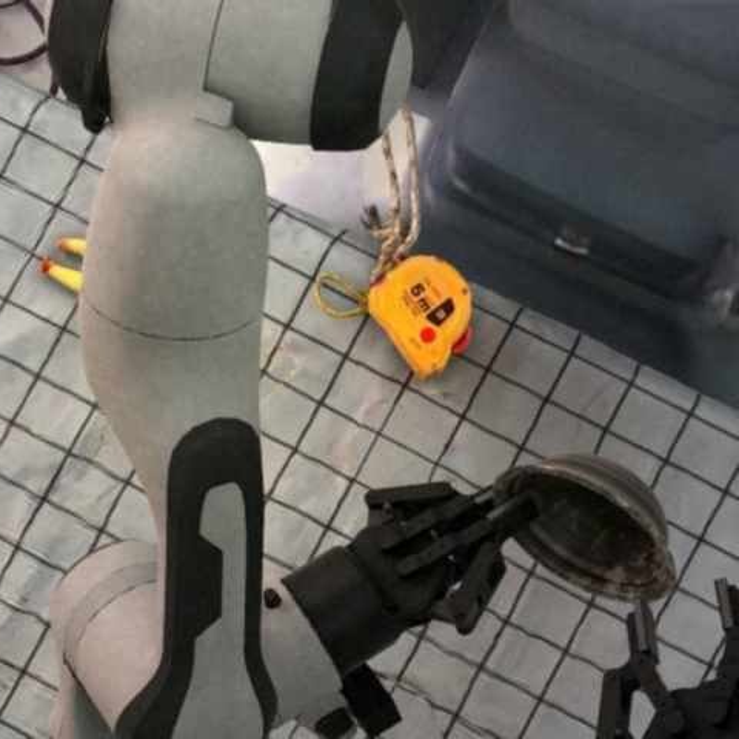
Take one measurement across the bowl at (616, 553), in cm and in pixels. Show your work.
Physical size ~ 12.7 cm
Edge pixels: (498, 475), (675, 564)
Size in the image = sqrt((675 - 498)**2 + (564 - 475)**2) = 198 px
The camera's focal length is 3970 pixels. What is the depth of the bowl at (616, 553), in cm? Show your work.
Distance from the camera = focal length * physical size / size in the image = 3970 * 12.7 / 198 = 254.6 cm
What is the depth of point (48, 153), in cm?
288.2
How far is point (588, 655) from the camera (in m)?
2.797
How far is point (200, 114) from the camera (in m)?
2.306
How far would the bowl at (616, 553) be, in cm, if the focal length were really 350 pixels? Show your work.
Distance from the camera = focal length * physical size / size in the image = 350 * 12.7 / 198 = 22.4 cm
